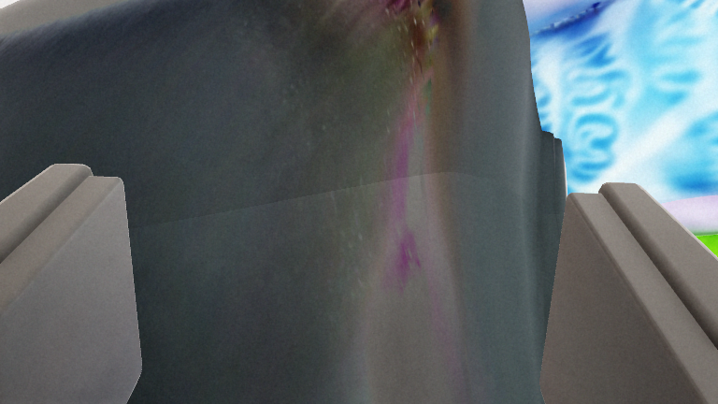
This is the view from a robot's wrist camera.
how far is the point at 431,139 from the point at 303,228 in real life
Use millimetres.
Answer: 32
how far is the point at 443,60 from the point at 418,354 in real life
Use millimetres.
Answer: 67
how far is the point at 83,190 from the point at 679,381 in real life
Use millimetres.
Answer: 50
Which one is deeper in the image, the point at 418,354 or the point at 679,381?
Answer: point at 418,354
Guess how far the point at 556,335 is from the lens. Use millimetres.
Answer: 72
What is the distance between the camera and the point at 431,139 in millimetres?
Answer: 151
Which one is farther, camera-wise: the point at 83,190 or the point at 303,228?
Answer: point at 303,228
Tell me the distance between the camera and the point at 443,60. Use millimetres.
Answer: 165
